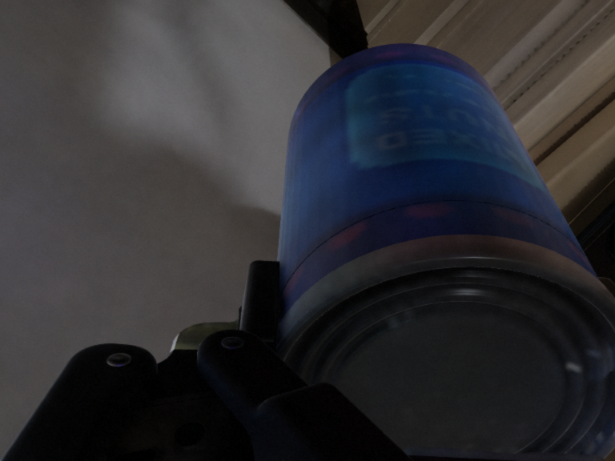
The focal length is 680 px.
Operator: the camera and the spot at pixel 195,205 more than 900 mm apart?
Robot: No
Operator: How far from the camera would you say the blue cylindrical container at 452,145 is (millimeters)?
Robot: 151
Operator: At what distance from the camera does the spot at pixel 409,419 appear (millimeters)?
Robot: 141
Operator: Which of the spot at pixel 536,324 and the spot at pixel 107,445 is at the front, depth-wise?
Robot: spot at pixel 107,445
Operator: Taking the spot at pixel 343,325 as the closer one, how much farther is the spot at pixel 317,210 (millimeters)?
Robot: 21
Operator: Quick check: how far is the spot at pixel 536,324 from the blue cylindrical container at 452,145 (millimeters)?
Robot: 45
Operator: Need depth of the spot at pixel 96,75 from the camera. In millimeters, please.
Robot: 429
